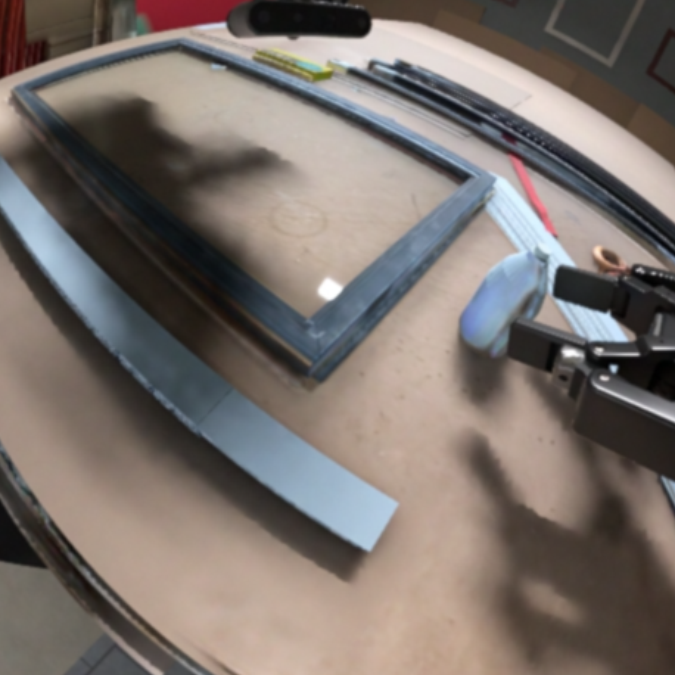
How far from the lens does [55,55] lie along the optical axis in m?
0.845

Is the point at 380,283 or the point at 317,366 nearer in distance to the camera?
the point at 317,366

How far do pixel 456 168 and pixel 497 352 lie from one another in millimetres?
211

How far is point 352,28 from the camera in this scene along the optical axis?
237 millimetres

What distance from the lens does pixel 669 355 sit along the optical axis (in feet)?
0.390

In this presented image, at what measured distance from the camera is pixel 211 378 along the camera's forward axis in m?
0.161

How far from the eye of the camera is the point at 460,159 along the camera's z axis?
33.7 centimetres

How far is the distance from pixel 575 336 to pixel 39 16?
1621 mm

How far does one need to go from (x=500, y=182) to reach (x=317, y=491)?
356mm

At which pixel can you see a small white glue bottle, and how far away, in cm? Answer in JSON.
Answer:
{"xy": [497, 291], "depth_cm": 19.1}

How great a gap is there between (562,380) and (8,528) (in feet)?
2.422

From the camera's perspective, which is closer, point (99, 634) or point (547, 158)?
point (547, 158)

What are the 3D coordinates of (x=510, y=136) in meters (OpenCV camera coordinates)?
(0.230, -0.266, 0.430)

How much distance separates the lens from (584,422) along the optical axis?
127mm

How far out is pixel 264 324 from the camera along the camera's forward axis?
188 mm

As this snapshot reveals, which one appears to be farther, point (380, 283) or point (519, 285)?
point (380, 283)

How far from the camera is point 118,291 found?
0.174 meters

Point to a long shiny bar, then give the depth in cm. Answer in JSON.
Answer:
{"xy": [565, 186], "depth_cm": 40.0}

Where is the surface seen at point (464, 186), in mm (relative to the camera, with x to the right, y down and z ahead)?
(114, -134, 314)
